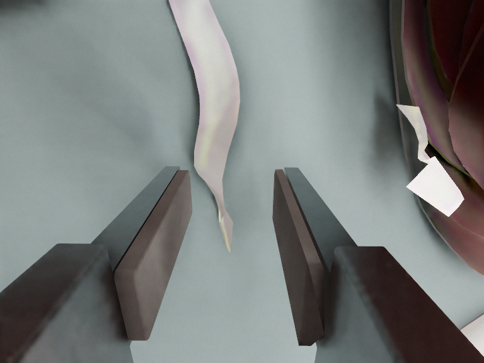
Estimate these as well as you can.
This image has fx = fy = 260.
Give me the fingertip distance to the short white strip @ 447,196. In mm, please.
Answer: 79 millimeters.
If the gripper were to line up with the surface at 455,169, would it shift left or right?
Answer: Right.
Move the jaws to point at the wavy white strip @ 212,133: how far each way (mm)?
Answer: Left by 7 millimeters; up by 14 millimeters.
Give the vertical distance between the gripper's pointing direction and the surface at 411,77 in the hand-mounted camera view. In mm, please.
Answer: Up by 31 millimeters.
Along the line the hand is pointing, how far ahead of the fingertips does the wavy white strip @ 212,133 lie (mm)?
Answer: 15 millimeters.
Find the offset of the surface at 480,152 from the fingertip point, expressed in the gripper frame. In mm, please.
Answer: Right by 86 millimeters; up by 7 millimeters; forward by 17 millimeters.
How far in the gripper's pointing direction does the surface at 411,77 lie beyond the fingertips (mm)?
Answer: 28 millimeters.
